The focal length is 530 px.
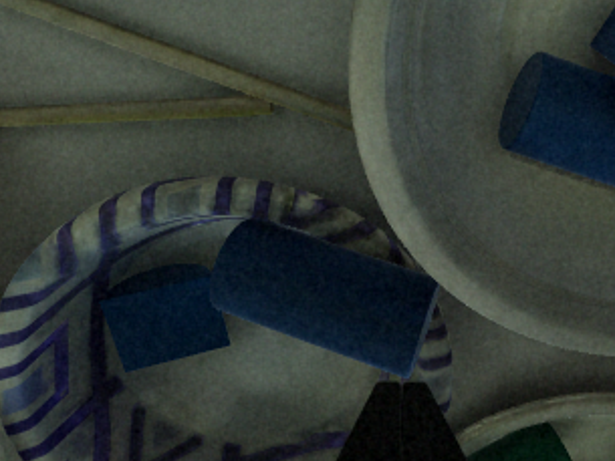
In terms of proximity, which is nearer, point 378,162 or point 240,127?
point 378,162

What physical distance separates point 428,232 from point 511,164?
5.9 centimetres

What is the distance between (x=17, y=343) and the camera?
0.185 m

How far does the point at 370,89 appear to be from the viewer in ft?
0.354

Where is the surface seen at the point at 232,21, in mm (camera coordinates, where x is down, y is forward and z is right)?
(-64, 166, -22)

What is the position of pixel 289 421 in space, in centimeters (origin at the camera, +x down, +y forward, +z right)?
(8.0, 23.5, -0.6)

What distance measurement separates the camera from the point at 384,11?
0.099 m

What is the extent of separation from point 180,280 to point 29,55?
8.6 centimetres

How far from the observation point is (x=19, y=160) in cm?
20.5

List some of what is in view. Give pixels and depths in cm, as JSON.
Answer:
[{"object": "wooden chopstick", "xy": [170, 53], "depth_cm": 17.0}, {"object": "half-round blue block", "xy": [164, 323], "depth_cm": 20.0}]

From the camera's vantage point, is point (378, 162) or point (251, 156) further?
point (251, 156)

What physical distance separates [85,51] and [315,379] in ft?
0.484

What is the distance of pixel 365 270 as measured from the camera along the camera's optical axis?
0.146m

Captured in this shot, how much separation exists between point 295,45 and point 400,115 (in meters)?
0.064

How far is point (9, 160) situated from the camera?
0.206m

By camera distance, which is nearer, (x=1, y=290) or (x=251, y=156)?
(x=251, y=156)

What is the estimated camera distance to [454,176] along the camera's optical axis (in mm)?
140

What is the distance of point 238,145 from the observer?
18.8cm
